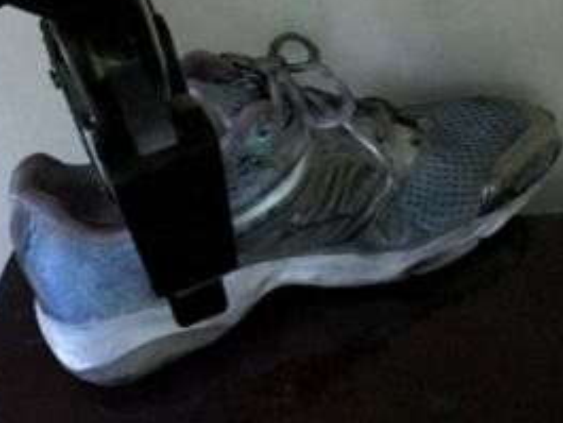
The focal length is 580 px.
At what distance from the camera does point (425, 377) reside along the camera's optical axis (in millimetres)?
255

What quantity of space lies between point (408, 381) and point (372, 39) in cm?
17.8

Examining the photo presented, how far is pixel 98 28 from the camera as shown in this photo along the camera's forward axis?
0.464 ft

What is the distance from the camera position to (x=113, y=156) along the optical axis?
127mm

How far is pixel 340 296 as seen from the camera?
295 mm

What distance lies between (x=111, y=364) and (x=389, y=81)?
0.704ft

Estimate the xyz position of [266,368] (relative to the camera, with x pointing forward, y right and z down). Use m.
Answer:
(0.266, -0.007, 0.075)

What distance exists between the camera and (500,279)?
0.293m

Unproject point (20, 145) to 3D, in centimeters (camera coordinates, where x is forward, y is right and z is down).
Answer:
(37.4, -17.2, -4.2)

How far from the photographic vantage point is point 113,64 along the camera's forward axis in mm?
147

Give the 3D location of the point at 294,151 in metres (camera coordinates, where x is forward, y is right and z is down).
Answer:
(0.237, 0.004, -0.021)

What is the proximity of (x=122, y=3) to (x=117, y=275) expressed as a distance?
119 mm

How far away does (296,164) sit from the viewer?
0.777ft

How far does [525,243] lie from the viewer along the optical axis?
310 mm

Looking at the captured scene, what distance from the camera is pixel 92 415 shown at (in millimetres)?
254
